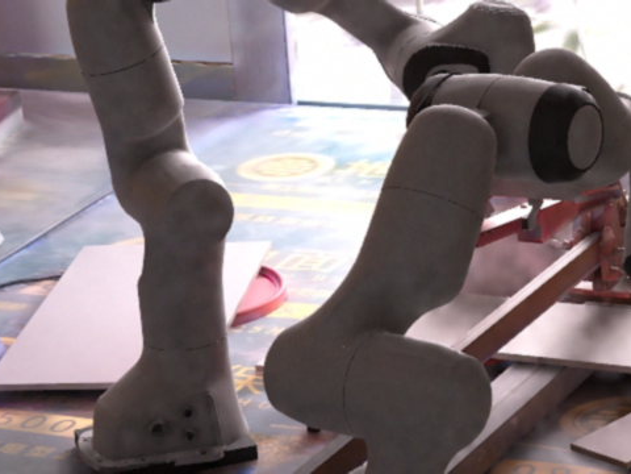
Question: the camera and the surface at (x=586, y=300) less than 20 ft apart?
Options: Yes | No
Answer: Yes

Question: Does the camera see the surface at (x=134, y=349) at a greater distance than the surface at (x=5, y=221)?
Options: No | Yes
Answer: No

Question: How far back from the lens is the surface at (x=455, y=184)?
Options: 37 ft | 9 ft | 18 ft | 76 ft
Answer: 9 ft

